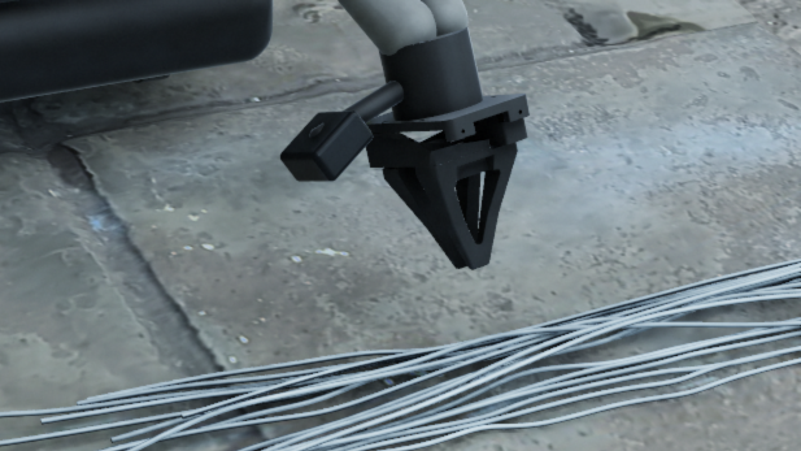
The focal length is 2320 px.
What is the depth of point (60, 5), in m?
1.59
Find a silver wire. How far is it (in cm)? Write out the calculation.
Position in the image: (139, 394)
Endpoints: (76, 402), (338, 367)
Size in the image = sqrt((338 - 76)^2 + (402 - 367)^2) = 264 px
Physical size ≈ 16.5 cm
Depth = focal length * physical size / size in the image = 2320 * 16.5 / 264 = 145.0 cm
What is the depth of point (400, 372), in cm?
144.6
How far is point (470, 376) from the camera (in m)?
1.43
